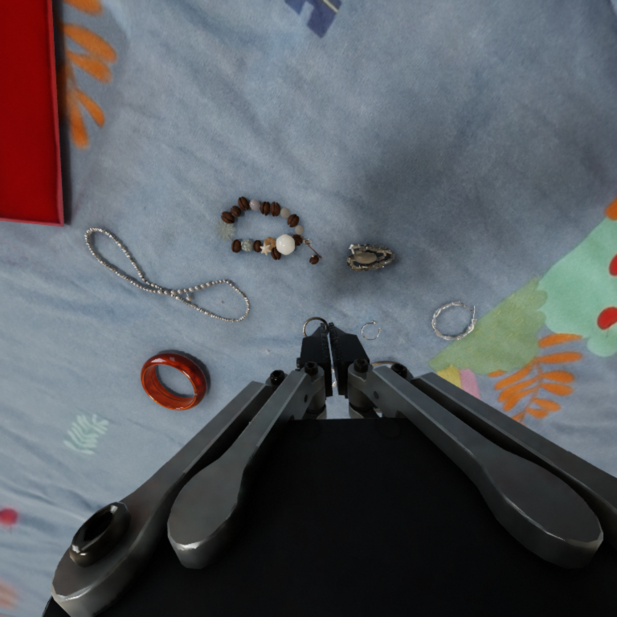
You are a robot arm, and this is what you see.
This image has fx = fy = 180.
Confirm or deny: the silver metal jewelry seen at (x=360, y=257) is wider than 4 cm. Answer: Nope.
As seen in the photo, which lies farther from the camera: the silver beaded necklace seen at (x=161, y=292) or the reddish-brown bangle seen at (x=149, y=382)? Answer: The reddish-brown bangle.
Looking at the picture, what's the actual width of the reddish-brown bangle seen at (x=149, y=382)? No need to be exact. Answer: 7 cm.
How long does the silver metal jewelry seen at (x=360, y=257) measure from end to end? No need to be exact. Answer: 4 cm.
